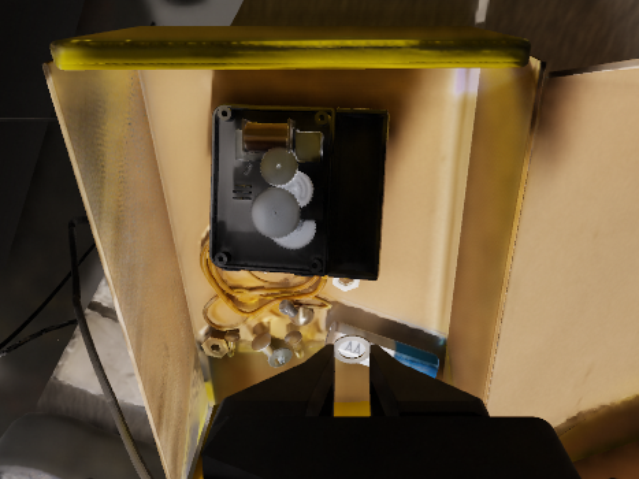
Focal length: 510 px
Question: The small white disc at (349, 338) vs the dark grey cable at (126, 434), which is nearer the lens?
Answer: The closer one is the small white disc.

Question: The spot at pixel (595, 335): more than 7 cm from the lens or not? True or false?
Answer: True

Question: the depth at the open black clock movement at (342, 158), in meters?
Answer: I'd say 0.170 m.

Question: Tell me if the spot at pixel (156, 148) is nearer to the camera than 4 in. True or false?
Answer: False

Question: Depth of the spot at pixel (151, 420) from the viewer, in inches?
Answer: Maybe 7.3 in.

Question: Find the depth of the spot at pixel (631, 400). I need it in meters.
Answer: Around 0.202 m.

